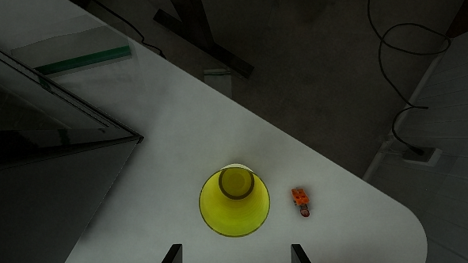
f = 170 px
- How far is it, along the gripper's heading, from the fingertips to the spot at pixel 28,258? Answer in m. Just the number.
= 0.032
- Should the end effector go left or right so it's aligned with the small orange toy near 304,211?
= right
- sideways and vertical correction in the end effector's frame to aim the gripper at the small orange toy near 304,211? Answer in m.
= right by 0.102; down by 0.019
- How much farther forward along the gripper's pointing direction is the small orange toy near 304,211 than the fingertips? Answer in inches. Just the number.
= 4.3
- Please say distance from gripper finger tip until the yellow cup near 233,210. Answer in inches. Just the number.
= 3.5
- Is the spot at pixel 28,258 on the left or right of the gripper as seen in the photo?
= left
